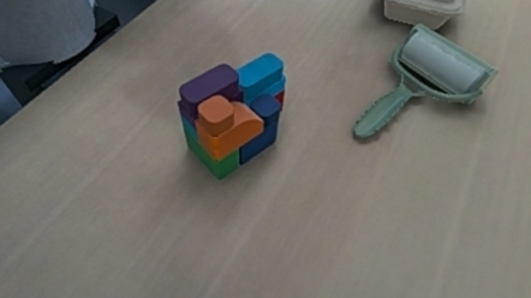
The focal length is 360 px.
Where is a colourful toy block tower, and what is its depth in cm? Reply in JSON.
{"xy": [218, 108], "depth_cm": 33.0}
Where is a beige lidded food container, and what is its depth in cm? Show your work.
Pixel: (397, 12)
Edge pixels: (384, 8), (443, 23)
Size in the image = sqrt((443 - 384)^2 + (23 - 8)^2) = 61 px
Actual size: about 8.9 cm
Depth = focal length * actual size / size in the image = 360 * 8.9 / 61 = 52.5 cm
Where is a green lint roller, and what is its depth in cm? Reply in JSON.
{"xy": [452, 60], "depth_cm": 44.8}
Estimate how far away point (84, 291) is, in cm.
32.9
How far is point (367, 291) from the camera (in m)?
0.332
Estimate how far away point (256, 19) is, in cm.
56.7
